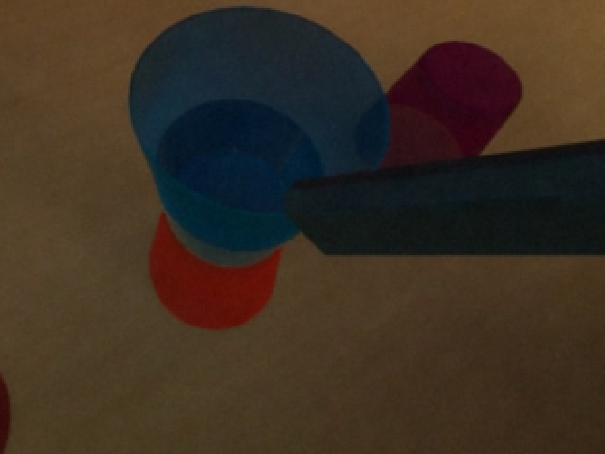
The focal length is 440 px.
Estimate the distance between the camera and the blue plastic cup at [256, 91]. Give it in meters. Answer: 0.173
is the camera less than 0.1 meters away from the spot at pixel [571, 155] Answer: yes
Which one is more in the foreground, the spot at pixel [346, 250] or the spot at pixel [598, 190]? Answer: spot at pixel [598, 190]
